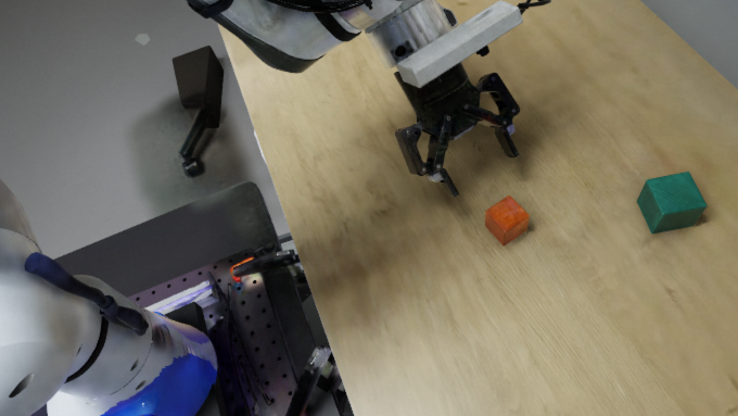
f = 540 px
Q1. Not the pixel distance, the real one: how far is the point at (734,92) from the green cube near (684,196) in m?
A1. 0.233 meters

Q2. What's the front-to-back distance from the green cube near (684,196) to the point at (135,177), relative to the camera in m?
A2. 1.437 meters

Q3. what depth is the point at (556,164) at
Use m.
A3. 0.744 meters

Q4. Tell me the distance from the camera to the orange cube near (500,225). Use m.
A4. 0.668 meters

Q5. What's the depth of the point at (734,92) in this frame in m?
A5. 0.754 meters

